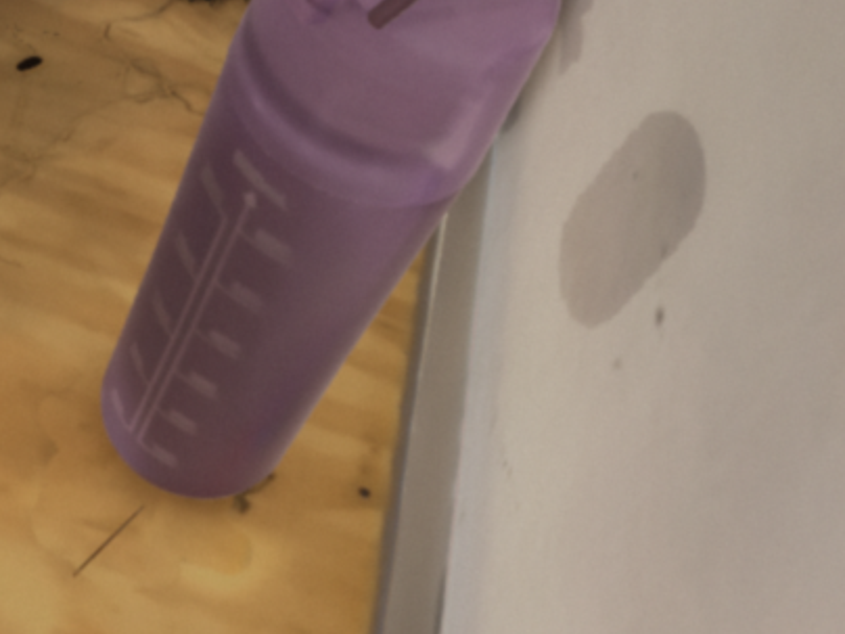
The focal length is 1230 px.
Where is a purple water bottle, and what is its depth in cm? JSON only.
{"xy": [287, 247], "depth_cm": 31.1}
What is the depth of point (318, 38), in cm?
26.6
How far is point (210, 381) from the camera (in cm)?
36.7
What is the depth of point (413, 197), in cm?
29.4
